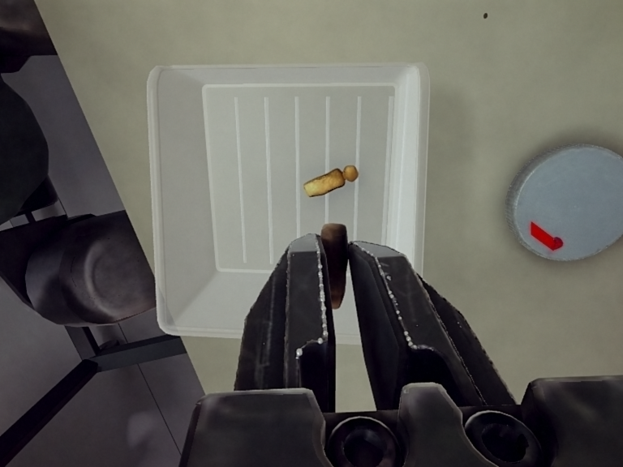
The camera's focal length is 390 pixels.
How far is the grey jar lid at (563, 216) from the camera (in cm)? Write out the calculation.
Physical size ~ 5.0 cm
Opposite edges: (563, 144), (563, 260)
Apparent size = 260 - 144 = 116 px
Depth = focal length * physical size / apparent size = 390 * 5.0 / 116 = 16.8 cm
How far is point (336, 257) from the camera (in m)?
0.102
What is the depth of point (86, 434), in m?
1.280
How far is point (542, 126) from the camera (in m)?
0.165
